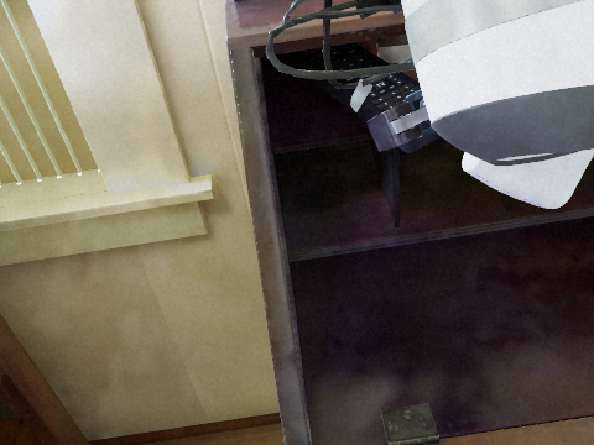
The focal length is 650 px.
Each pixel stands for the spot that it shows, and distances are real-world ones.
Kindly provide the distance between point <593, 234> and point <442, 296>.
The segment joining point <593, 234> and point <442, 296> has a length of 177 mm.
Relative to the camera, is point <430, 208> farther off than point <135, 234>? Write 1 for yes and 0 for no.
0
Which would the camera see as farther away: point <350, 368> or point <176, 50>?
Of point <350, 368> and point <176, 50>, the more distant from the viewpoint is point <176, 50>.
